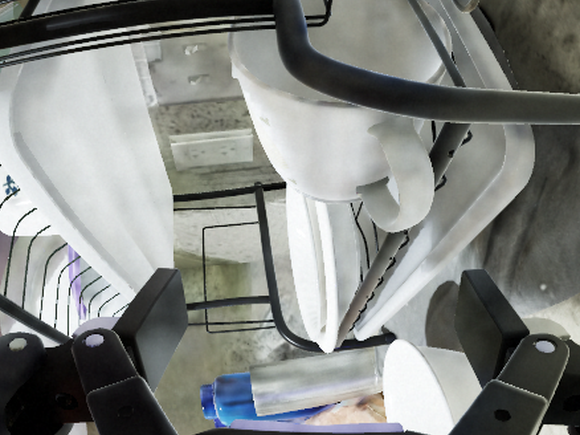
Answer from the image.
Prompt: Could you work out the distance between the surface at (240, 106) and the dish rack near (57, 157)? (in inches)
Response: Roughly 13.7 inches in a straight line.

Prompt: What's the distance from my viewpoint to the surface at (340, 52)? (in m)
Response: It's roughly 0.251 meters from the lens.

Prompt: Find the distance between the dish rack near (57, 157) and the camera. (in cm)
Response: Roughly 19.7 centimeters.

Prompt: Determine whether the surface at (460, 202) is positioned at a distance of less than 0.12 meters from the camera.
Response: nope

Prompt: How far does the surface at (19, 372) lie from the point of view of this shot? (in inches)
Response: About 3.0 inches from the camera.

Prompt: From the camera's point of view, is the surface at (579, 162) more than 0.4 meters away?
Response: nope

